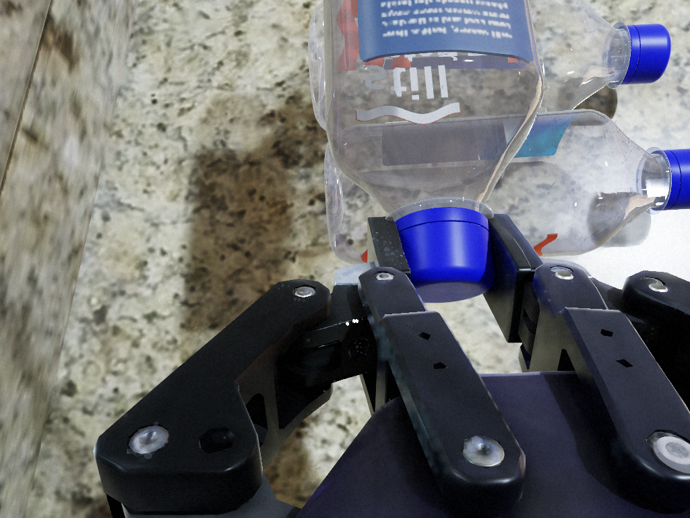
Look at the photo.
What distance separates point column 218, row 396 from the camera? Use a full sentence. Point column 218, row 396 lies at roughly 8.9 cm from the camera.
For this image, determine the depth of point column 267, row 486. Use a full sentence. Looking through the camera, point column 267, row 486 is about 8.4 cm away.
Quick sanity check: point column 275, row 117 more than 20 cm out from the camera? Yes.
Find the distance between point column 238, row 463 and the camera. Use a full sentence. In camera coordinates, point column 238, row 463 has a depth of 7.7 cm.
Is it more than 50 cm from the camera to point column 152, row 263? No.
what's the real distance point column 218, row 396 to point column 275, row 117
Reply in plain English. Straight-line distance, point column 218, row 396 to point column 275, row 117: 25.9 cm.
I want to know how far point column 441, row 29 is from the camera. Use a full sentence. Along the camera's viewing axis, point column 441, row 29 is 14.8 cm out.
